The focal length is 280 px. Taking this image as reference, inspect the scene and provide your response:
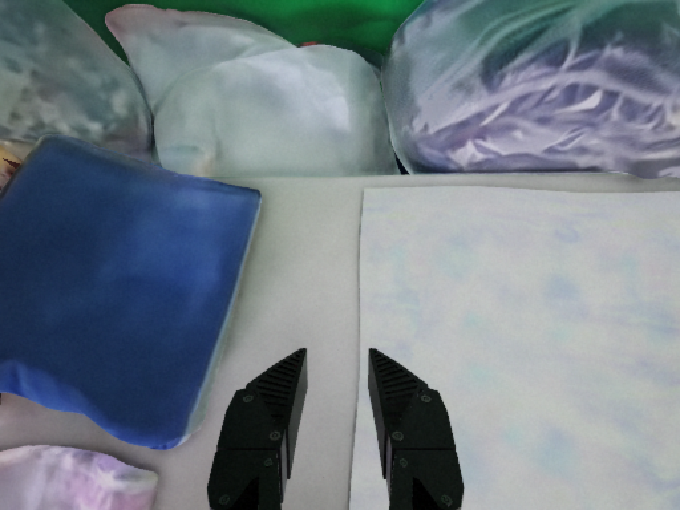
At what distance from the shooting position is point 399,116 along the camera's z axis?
0.963 feet

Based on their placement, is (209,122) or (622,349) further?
(209,122)

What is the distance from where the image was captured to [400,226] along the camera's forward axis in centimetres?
26.0

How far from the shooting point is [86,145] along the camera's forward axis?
24.5 centimetres

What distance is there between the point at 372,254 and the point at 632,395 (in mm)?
234

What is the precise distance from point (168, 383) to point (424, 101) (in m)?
0.318

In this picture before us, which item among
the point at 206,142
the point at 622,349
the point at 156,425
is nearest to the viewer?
the point at 156,425

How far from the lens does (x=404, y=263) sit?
0.255 meters

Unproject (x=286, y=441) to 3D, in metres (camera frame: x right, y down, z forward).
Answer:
(-0.022, 0.076, 0.116)

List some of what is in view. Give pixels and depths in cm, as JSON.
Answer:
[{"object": "folded blue cloth", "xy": [125, 341], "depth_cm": 21.5}]

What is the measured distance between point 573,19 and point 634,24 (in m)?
0.035

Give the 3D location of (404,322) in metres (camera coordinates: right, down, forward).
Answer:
(0.056, 0.058, 0.246)

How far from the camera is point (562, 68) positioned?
7.35 inches

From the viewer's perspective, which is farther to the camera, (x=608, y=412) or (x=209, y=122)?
(x=209, y=122)

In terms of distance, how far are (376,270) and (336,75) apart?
0.214 meters

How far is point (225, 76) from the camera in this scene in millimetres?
303

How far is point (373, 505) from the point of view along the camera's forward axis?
0.732 feet

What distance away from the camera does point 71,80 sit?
29.6cm
